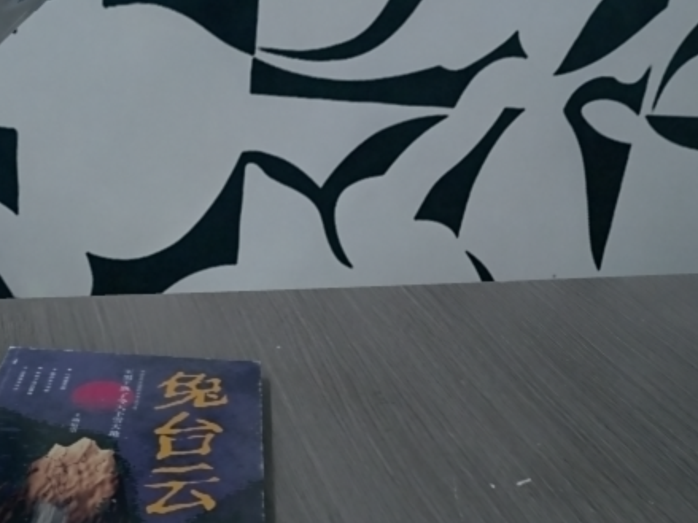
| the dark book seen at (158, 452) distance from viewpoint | 433 millimetres. |
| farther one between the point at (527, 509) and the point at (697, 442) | The point at (697, 442). |
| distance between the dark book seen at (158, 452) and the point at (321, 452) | 89 millimetres. |
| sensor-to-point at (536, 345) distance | 624 millimetres. |
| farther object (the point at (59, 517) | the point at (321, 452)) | The point at (321, 452). |
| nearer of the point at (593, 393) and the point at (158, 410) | The point at (158, 410). |
